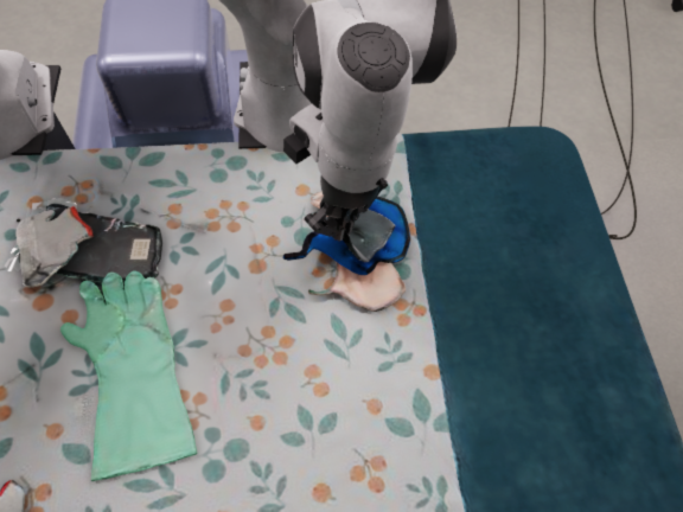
Please give distance of the point at (183, 388) from the point at (265, 36).
Options: 50 cm | 79 cm
50 cm

i need the depth for the white glove near (40, 237)
Options: 62 cm | 88 cm
88 cm

Given the point at (112, 32) and the point at (183, 388), return the one farther from the camera.
Options: the point at (112, 32) | the point at (183, 388)
the point at (112, 32)

